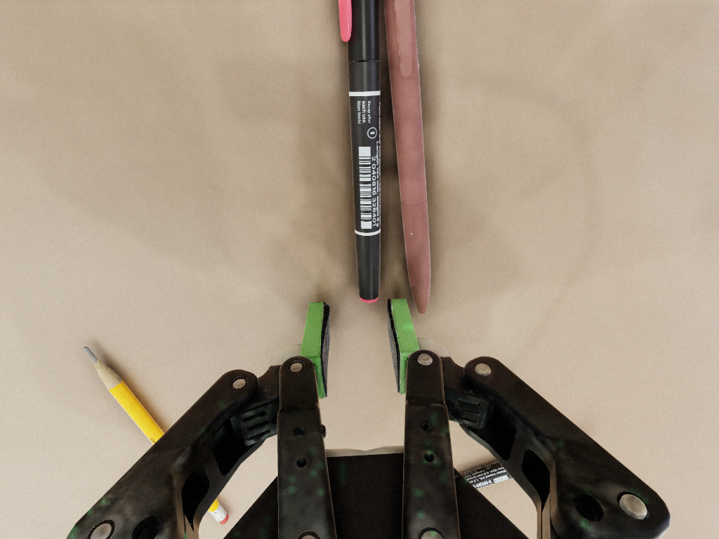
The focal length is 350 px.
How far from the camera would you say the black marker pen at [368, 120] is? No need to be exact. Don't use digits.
twelve centimetres
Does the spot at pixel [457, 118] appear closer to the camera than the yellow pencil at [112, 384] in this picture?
yep
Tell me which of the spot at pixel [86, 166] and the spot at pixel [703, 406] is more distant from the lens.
the spot at pixel [703, 406]
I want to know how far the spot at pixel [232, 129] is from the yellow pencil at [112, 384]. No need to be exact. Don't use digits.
fifteen centimetres
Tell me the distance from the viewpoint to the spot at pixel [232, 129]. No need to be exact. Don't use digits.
thirteen centimetres
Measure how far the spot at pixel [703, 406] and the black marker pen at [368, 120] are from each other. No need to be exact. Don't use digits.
twenty-six centimetres
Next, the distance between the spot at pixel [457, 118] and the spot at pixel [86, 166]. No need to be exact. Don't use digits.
fourteen centimetres
